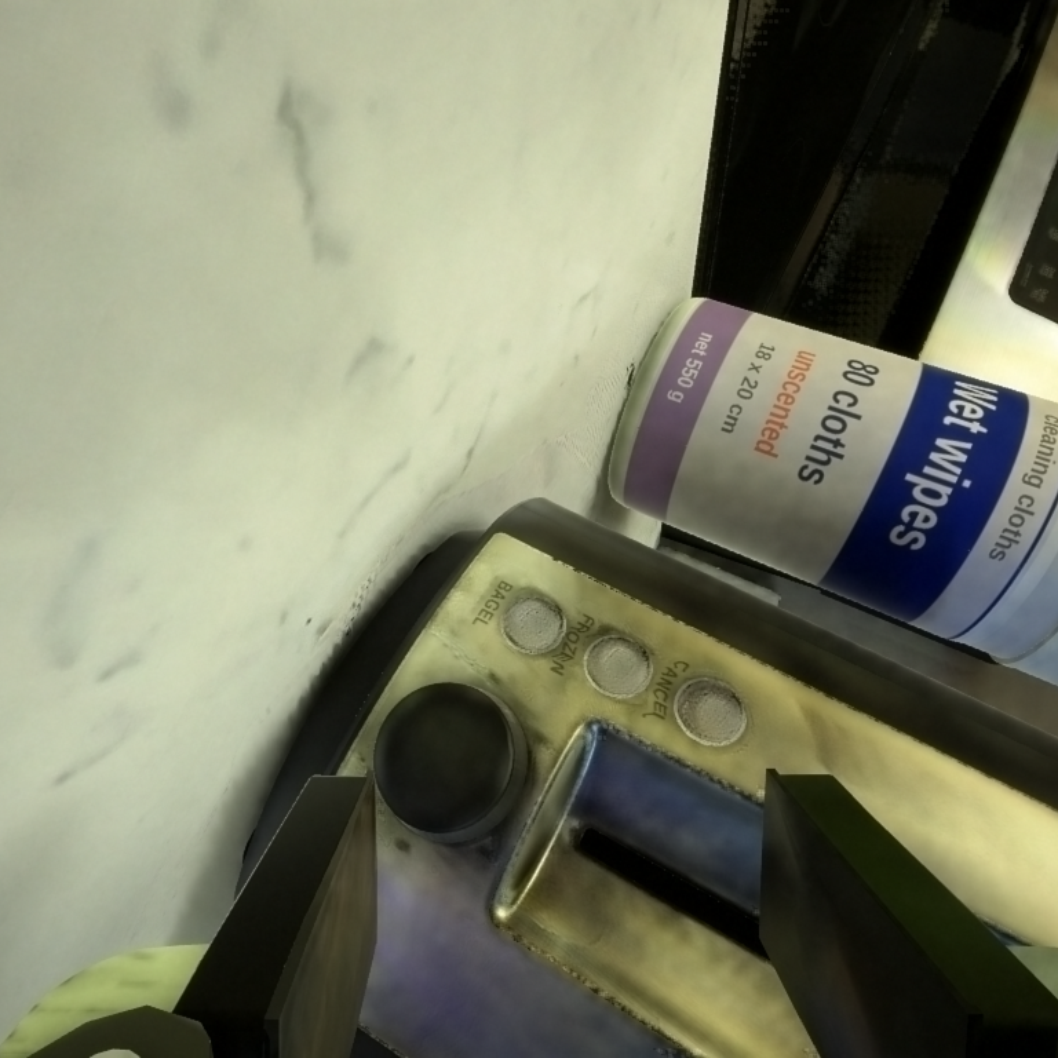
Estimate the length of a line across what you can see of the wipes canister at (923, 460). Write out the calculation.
True size ≈ 10.2 cm
Edge pixels: (875, 610), (953, 371)
Apparent size = sqrt((953 - 875)^2 + (610 - 371)^2) = 251 px
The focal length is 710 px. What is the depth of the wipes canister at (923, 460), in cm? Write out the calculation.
Depth = focal length * true size / apparent size = 710 * 10.2 / 251 = 28.9 cm
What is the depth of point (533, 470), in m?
0.240
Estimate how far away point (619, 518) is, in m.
0.414
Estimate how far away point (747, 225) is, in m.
0.399
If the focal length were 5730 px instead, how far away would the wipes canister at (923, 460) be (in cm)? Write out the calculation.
Depth = focal length * true size / apparent size = 5730 * 10.2 / 251 = 232.9 cm
